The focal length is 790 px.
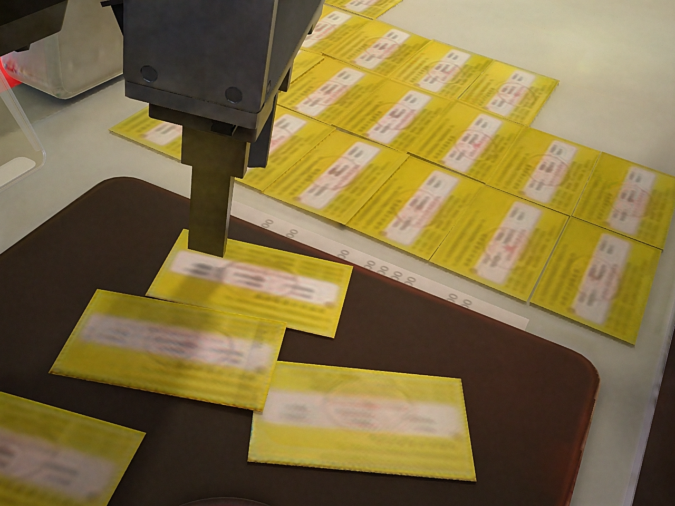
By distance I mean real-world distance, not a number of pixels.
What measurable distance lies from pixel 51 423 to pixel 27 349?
43mm

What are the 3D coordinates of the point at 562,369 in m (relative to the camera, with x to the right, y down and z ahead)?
(0.105, 0.054, 0.369)

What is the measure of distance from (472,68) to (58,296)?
15.04 inches

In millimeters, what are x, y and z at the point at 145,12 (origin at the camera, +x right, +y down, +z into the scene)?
(-56, -70, 228)

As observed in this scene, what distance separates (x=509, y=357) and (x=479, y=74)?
0.305 m

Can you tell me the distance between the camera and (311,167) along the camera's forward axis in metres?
0.477

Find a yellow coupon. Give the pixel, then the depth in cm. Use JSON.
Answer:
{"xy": [333, 88], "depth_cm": 55.9}

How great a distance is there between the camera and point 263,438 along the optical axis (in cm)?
31.4

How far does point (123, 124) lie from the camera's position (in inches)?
19.16

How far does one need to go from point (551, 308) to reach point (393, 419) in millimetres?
121

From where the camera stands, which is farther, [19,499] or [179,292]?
[179,292]

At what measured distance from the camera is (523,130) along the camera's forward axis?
549 millimetres

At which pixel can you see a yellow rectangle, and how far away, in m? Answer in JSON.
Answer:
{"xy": [315, 305], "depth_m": 0.378}

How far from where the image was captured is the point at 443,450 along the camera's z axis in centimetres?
32.2

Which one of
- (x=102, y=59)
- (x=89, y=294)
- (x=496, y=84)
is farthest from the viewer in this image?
(x=496, y=84)

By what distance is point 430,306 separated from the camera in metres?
0.391

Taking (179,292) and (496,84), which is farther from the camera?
(496,84)

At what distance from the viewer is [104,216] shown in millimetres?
412

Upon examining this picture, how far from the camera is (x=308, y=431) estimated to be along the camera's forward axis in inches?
12.60
